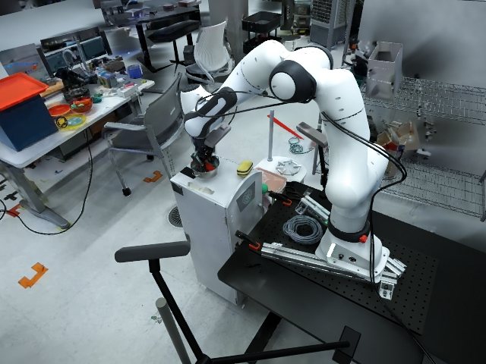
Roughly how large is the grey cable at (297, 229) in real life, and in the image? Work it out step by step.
True size ≈ 15.1 cm
Endpoints: (282, 229), (321, 229)
Apparent size = 321 - 282 = 39 px
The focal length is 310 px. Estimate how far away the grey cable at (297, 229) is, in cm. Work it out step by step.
Depth = focal length × true size / apparent size = 310 × 15.1 / 39 = 120.0 cm
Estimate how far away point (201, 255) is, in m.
1.610
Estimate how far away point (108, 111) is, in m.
2.600
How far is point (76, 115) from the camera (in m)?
2.533
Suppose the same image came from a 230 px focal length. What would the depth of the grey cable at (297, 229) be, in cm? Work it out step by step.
Depth = focal length × true size / apparent size = 230 × 15.1 / 39 = 89.1 cm
